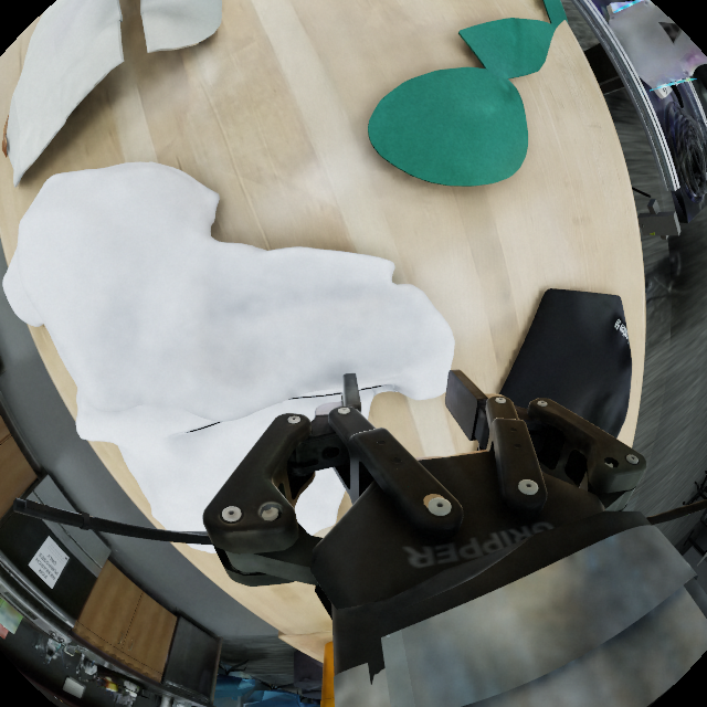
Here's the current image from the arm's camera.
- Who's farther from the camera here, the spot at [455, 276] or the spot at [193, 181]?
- The spot at [455, 276]
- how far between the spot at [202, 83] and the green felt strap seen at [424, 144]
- Roughly 16.5 cm
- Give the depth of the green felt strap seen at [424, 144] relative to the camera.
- Roughly 16.7 cm
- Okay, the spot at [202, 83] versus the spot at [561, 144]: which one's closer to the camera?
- The spot at [202, 83]
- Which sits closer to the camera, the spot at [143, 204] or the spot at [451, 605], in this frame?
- The spot at [451, 605]
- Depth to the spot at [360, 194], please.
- Roughly 19.2 cm
